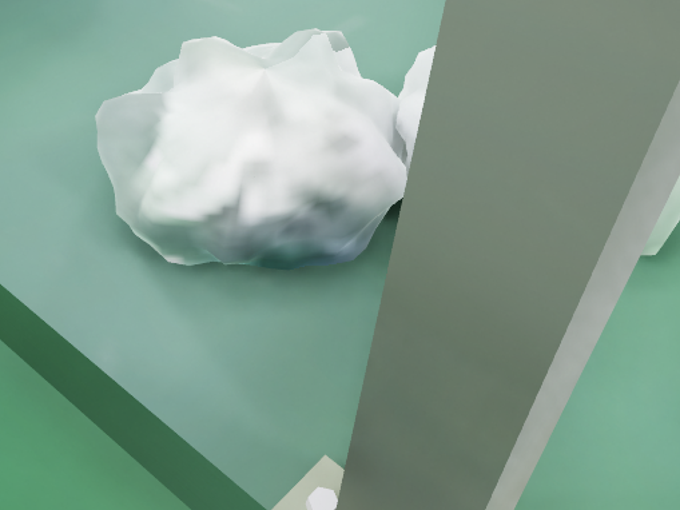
Say the depth of the surface at (603, 147). I need it in centimeters.

14.8 cm.

Kindly provide the distance between the surface at (438, 167) and the surface at (655, 282). I need it in centimeters.

28.2 cm.

Not the pixel distance, the real one: how far is the surface at (219, 291) from the surface at (603, 147), in centimeters?

26.5 cm.

I want to know how far the surface at (655, 282) is from the camera. I need it in centimeters.

42.5 cm.

What's the extra depth of the surface at (28, 122) beyond the surface at (142, 421), in centimeters?

11.2 cm.

